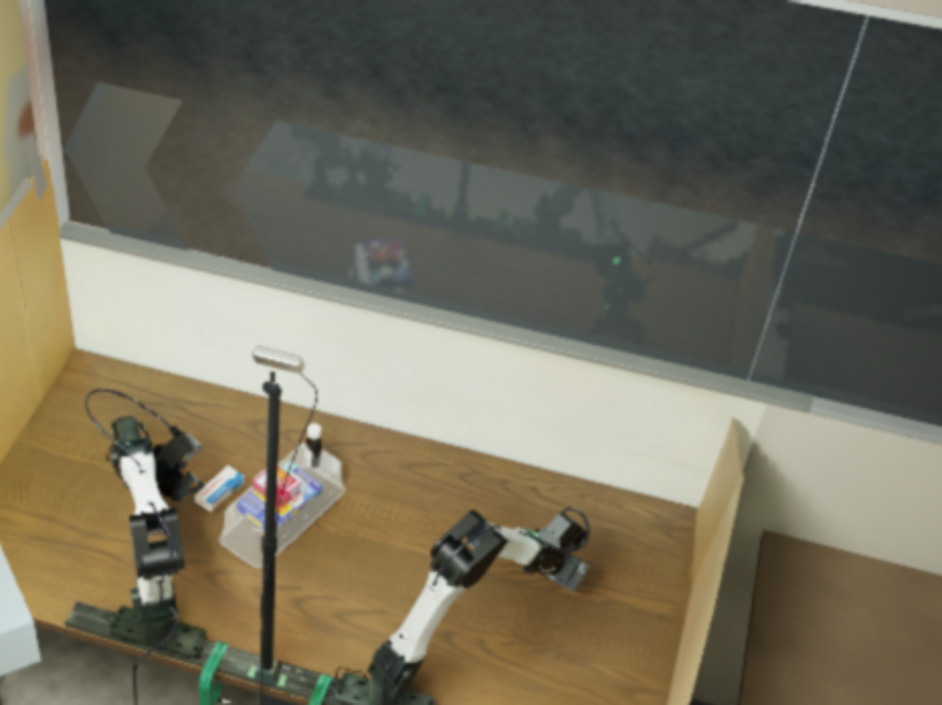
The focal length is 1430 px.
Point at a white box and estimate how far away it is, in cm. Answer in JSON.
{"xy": [217, 491], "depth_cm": 330.9}
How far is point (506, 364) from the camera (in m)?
3.241
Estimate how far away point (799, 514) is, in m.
3.271
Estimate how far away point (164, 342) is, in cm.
355.2
